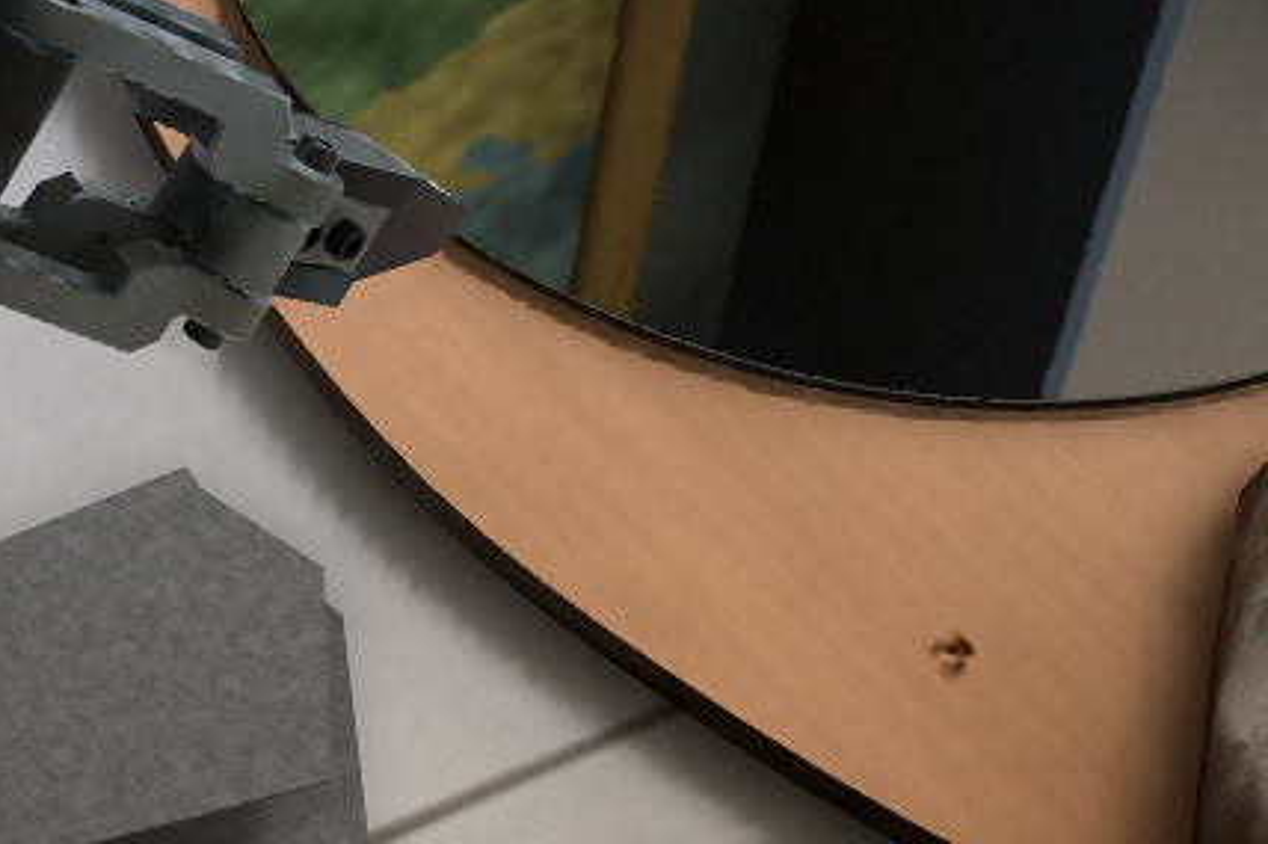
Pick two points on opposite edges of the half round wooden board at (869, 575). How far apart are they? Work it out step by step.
True size: about 16.0 cm
Edge pixels: (412, 496), (1214, 636)
Size in the image = sqrt((1214 - 412)^2 + (636 - 496)^2) = 814 px
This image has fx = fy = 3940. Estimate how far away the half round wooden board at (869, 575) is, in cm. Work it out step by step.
Depth = focal length * true size / size in the image = 3940 * 16.0 / 814 = 77.4 cm
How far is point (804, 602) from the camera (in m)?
0.772
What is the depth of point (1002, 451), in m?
0.805
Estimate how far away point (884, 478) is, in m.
0.797
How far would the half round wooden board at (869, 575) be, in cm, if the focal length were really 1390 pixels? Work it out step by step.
Depth = focal length * true size / size in the image = 1390 * 16.0 / 814 = 27.3 cm
